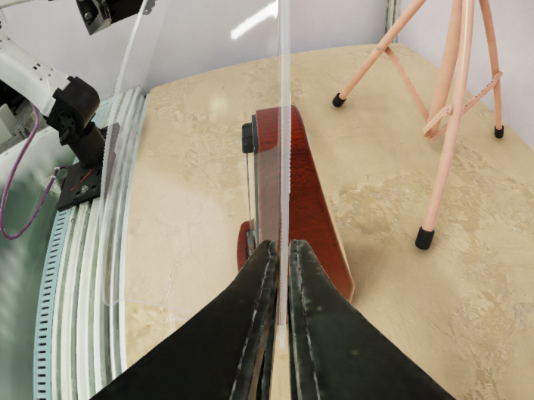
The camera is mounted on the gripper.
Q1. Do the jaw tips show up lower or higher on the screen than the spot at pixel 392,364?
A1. The jaw tips are higher in the photo.

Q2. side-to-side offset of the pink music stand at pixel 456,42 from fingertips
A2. For the pink music stand at pixel 456,42: 19.4 cm right.

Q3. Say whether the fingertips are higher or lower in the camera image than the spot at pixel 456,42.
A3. In the camera image, the fingertips appear lower than the spot at pixel 456,42.

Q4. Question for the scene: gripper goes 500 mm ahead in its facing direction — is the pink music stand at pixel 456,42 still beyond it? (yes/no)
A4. no

